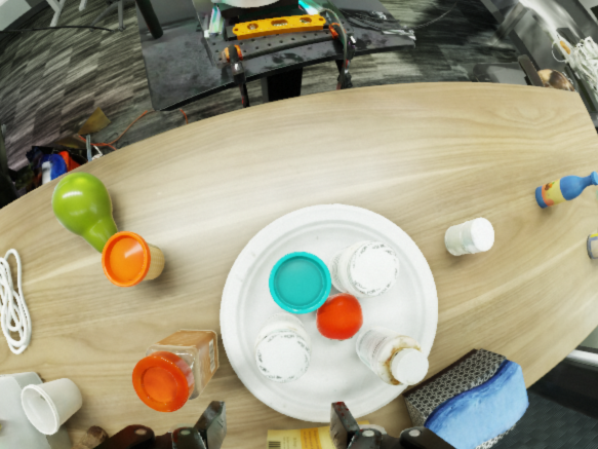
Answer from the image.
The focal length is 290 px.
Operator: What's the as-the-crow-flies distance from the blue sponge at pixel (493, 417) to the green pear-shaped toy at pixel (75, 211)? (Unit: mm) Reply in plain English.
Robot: The straight-line distance between the blue sponge at pixel (493, 417) and the green pear-shaped toy at pixel (75, 211) is 455 mm.
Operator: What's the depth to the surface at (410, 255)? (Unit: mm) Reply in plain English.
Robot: The camera depth at the surface at (410, 255) is 269 mm.
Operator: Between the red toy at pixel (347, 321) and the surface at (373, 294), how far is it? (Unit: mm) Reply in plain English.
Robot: Straight-line distance, the surface at (373, 294) to the red toy at pixel (347, 321): 48 mm.
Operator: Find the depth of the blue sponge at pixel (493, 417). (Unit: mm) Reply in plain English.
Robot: The camera depth at the blue sponge at pixel (493, 417) is 186 mm.
